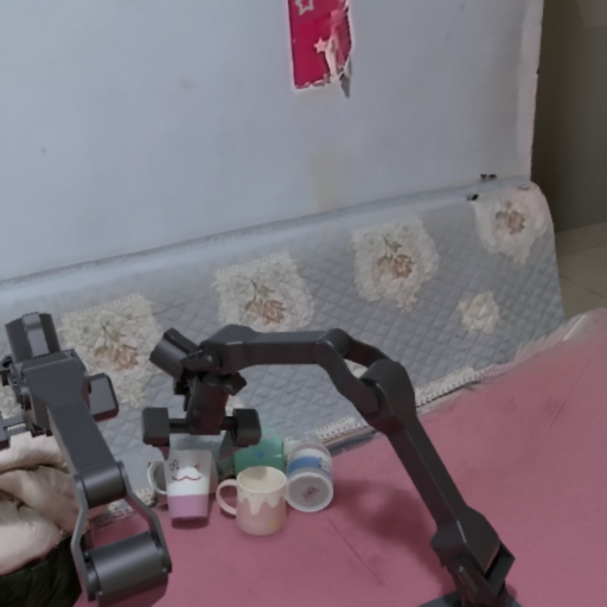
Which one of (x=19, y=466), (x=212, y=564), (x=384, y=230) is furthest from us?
(x=384, y=230)

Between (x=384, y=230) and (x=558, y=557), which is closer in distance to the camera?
(x=558, y=557)

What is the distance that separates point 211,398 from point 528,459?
0.605 m

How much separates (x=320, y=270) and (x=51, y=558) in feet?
2.393

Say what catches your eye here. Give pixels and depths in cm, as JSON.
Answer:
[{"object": "white pink face mug", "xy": [184, 470], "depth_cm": 148.7}, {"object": "pink drip mug", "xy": [254, 512], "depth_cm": 146.5}]

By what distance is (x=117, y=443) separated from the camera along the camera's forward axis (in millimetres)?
1632

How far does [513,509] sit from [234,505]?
1.561ft

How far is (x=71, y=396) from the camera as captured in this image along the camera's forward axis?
974 mm

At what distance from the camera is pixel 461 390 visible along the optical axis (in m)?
1.847

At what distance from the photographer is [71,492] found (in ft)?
4.619

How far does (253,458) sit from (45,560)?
1.324 feet

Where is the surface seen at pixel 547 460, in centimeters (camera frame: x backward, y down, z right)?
(-157.1, 27.5, 42.6)

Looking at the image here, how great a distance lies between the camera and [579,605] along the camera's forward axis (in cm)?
128.8

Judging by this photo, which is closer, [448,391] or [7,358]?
[7,358]

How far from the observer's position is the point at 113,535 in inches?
58.93

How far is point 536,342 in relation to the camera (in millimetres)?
1890

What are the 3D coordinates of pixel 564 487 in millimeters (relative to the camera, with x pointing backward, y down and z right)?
(-1496, 307, 436)

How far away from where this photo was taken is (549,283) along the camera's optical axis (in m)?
1.946
